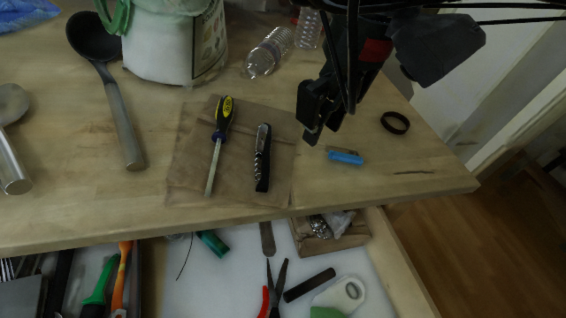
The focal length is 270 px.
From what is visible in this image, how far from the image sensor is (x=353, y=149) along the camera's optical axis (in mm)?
468

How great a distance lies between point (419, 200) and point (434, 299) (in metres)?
0.57

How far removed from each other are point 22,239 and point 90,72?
1.007ft

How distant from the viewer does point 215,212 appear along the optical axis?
0.34 m

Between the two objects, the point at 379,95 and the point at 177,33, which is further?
the point at 379,95

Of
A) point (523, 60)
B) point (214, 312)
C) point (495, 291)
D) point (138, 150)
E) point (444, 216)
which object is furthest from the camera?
point (444, 216)

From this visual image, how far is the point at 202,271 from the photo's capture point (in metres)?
0.47

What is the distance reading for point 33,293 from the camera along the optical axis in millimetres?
377

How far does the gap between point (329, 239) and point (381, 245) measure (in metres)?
0.10

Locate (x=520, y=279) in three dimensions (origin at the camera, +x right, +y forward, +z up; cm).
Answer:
(123.7, 141.1, -62.9)

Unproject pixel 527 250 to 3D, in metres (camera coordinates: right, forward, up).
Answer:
(1.398, 1.547, -0.523)

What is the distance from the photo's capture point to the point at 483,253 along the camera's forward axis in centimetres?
147.6

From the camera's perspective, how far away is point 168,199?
339 millimetres

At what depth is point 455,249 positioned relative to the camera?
4.777 ft

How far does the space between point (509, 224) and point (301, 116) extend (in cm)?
196.1

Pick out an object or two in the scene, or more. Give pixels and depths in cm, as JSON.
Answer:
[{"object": "black corkscrew", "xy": [263, 183], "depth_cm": 36.7}, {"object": "black ladle", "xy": [105, 49], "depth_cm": 50.6}, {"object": "small blue clip", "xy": [336, 156], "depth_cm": 43.2}, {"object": "yellow black screwdriver", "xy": [221, 110], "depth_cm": 42.6}, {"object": "black handle", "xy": [329, 273], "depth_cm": 49.2}]

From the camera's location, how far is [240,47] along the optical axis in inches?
24.69

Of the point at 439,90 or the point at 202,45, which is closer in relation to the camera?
the point at 202,45
